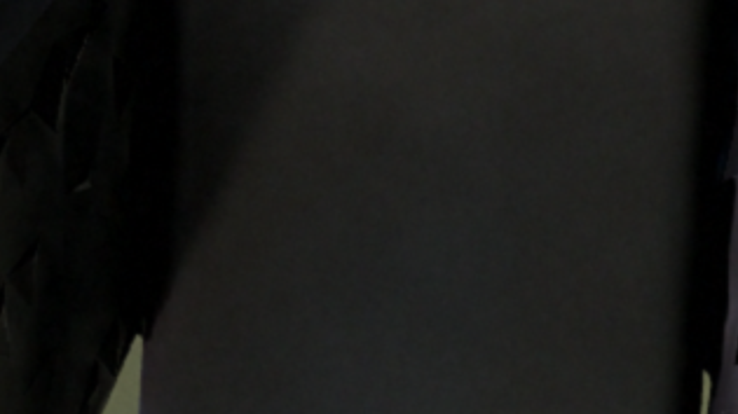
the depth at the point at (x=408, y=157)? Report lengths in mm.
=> 77 mm
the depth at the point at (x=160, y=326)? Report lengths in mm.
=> 78 mm
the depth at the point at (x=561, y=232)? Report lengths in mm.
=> 77 mm
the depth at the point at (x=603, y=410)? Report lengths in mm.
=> 76 mm
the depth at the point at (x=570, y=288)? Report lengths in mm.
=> 77 mm
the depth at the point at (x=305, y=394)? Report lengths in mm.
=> 77 mm
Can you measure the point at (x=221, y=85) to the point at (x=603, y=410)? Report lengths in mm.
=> 23 mm
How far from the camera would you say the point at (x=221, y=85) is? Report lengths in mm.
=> 78 mm
